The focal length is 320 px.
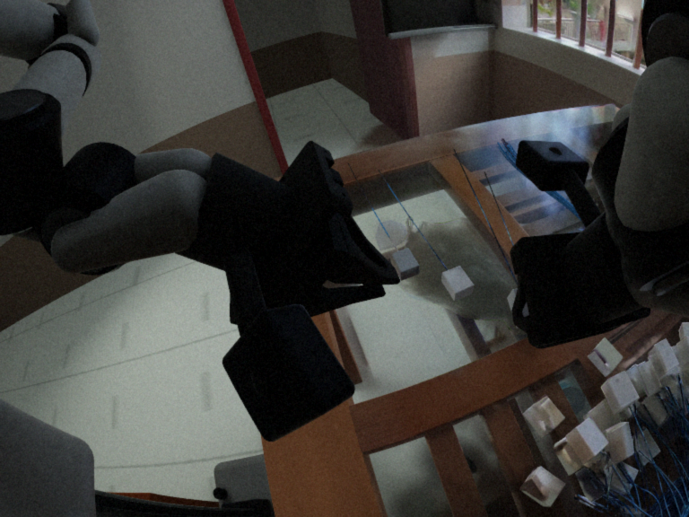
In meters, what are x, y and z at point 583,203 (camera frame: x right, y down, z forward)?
(0.146, -0.034, 0.157)

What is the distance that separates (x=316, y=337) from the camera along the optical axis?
4.54 inches

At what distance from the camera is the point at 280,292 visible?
16.9 cm

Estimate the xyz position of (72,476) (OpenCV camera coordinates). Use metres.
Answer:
(-0.244, 0.195, 0.167)

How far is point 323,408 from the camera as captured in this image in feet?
0.314

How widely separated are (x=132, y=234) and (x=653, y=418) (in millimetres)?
416

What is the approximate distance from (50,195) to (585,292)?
26.7 centimetres

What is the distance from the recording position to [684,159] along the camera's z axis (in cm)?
3.6

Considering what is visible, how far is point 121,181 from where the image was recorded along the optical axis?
0.420 ft

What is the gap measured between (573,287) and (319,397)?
14.7cm

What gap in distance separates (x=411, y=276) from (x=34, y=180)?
36.5 centimetres

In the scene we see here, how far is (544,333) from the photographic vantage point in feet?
0.498

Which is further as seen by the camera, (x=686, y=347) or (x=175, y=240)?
(x=686, y=347)

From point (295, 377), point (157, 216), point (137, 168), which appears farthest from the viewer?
point (137, 168)

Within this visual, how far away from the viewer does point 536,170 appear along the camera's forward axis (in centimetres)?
18.5

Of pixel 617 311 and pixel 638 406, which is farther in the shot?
pixel 638 406

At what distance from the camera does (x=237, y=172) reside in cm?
14.4
